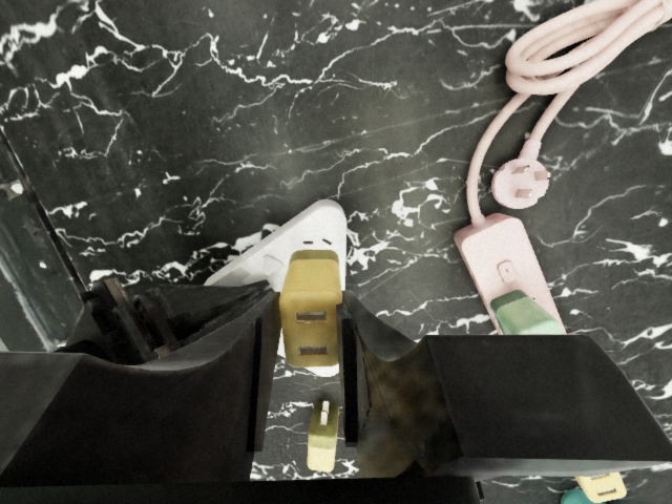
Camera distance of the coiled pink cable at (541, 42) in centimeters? About 19.1 centimeters.
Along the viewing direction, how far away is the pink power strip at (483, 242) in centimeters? About 21.5 centimeters.
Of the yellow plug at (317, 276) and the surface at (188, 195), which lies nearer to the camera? The yellow plug at (317, 276).
